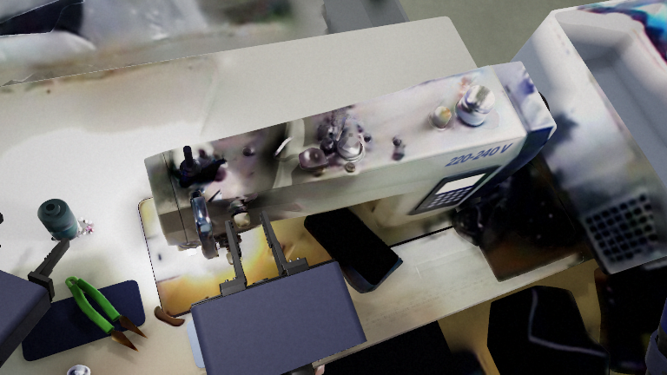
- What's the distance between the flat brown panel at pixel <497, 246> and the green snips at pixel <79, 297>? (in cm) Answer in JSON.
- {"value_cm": 65.1}
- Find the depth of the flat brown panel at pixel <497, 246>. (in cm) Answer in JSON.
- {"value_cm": 81.2}
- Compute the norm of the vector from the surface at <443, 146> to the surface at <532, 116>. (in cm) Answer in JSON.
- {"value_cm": 15.1}
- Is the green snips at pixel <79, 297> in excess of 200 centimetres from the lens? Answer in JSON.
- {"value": false}
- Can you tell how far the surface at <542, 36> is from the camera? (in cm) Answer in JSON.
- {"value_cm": 83.1}
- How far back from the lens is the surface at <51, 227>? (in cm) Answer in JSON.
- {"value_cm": 62.8}
